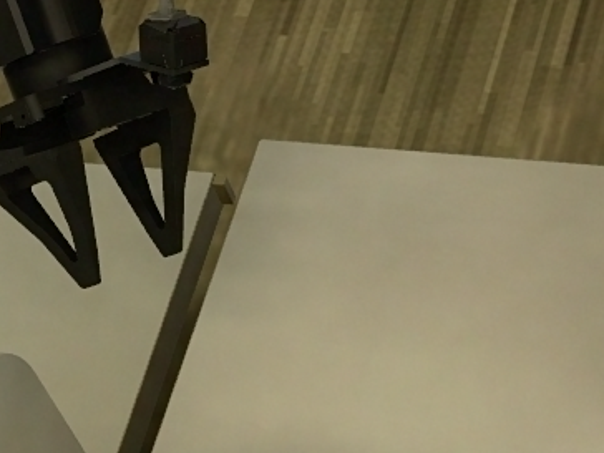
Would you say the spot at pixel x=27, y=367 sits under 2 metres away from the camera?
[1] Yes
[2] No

1

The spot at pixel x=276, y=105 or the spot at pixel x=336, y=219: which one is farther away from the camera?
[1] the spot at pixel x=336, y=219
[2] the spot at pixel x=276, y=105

2

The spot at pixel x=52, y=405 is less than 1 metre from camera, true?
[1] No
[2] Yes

1

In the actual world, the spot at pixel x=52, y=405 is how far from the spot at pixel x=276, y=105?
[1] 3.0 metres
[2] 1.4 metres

2

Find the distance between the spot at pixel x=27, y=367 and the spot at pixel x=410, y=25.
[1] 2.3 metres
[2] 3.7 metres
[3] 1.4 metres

3

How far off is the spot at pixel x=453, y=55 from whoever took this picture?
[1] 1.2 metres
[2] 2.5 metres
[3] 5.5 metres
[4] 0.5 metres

2

